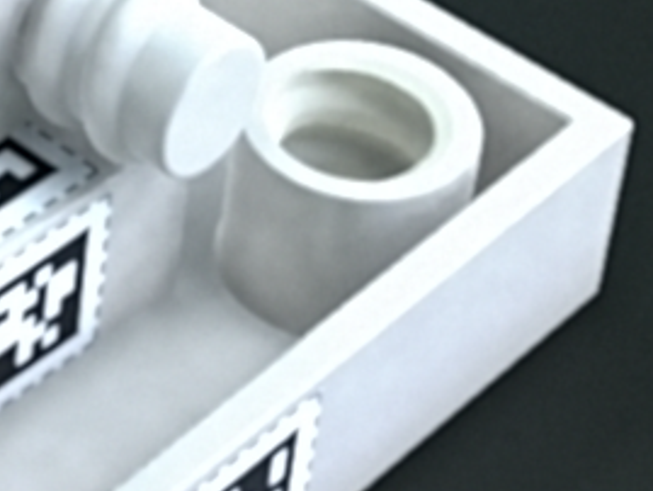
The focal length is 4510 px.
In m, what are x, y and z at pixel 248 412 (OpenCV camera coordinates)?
(-0.009, 0.020, 0.551)

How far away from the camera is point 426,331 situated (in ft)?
1.895

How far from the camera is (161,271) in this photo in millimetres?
596

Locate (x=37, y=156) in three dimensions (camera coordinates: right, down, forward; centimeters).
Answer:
(-3.7, -1.1, 57.3)

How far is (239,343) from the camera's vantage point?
596 mm

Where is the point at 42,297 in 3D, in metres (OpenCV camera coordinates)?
(-0.036, 0.007, 0.573)

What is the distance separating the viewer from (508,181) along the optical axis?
0.588m

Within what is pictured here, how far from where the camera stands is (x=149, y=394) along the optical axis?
587 millimetres

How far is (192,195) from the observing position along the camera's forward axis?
0.616 metres

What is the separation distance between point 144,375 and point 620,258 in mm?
77

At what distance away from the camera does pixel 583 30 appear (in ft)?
2.177

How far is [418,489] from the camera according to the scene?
0.589 m

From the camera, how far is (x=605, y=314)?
61.9 cm
